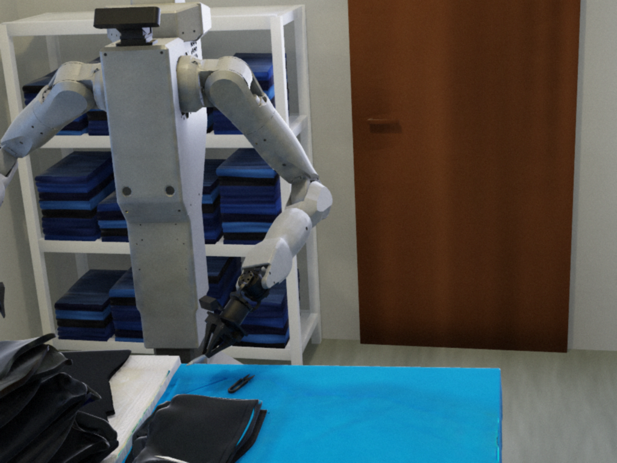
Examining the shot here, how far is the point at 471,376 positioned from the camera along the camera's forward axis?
2.39 meters

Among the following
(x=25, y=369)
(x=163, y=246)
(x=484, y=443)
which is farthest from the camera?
(x=163, y=246)

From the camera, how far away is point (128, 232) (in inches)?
107.17

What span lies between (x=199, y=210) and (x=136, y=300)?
1.037 ft

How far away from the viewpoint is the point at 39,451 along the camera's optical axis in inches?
71.04

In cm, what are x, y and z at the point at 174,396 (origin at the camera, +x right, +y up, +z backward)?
(-31.5, -38.9, -226.9)

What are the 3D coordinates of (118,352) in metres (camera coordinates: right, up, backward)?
(-0.496, -0.315, -2.517)

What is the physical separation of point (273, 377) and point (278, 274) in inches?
10.39

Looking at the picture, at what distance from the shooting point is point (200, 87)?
259.9cm

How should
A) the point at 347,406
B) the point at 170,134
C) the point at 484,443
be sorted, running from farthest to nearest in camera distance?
the point at 170,134 → the point at 347,406 → the point at 484,443

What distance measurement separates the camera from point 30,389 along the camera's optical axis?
6.078 feet

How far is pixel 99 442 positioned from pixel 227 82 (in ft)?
3.47

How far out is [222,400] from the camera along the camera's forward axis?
226.4 cm

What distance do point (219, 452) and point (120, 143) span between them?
93.0 cm

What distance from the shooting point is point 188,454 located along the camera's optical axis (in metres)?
2.06

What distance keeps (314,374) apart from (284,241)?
14.22 inches

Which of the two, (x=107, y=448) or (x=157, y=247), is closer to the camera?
(x=107, y=448)

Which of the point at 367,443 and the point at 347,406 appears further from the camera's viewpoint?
the point at 347,406

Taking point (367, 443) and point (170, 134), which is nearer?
point (367, 443)

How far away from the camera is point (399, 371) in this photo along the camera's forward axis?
2431 mm

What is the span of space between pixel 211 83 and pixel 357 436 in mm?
1022

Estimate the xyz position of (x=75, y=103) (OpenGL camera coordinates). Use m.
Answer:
(-0.642, 0.352, -2.652)

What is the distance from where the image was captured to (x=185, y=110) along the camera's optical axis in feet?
8.60
